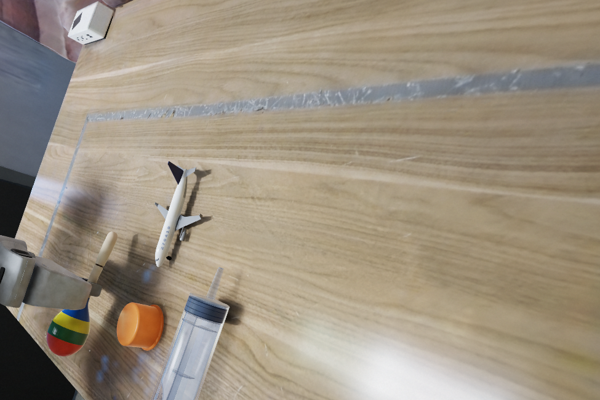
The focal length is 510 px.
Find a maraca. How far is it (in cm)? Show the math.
Pixel: (76, 333)
Opposite edges: (49, 325), (89, 326)
Span in pixels = sqrt((89 - 49)**2 + (326 - 325)**2) = 40 px
Physical span ~ 5.6 cm
Depth = focal length * physical span / span in pixels = 510 * 5.6 / 40 = 71.4 cm
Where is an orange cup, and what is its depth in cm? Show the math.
Pixel: (146, 322)
Opposite edges: (135, 347), (144, 304)
Span in pixels = sqrt((144 - 135)**2 + (347 - 304)**2) = 44 px
Physical span ~ 5.5 cm
Depth = focal length * physical span / span in pixels = 510 * 5.5 / 44 = 63.8 cm
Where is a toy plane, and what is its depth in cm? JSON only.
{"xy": [179, 196], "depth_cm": 69.4}
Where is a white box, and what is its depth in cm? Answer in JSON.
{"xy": [94, 24], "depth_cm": 116.6}
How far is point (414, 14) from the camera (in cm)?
50.2
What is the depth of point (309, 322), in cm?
48.9
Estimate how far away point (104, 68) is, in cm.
113.5
